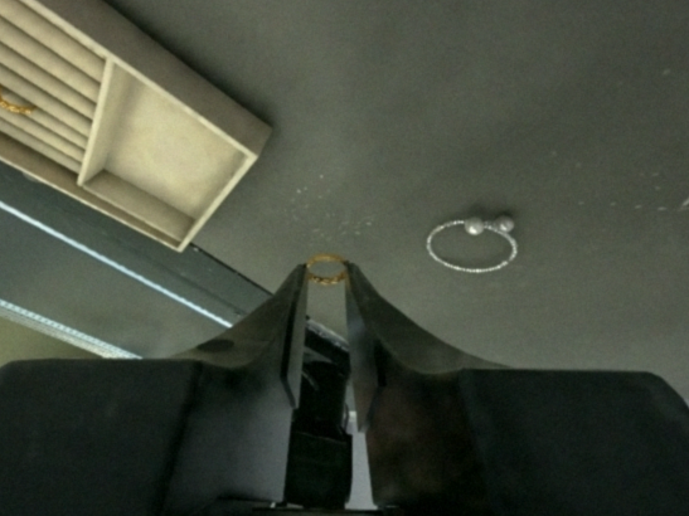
**Question:** Is the gripper going to be short of the silver bracelet at (475, 228) even after moving 60 mm in the direction it points? Answer yes or no.
**Answer:** No.

**Question:** Where does the silver bracelet at (475, 228) sit laterally compared with the fingertips? Measure in mm. Digits only. Count right as positive.
**Answer:** +91

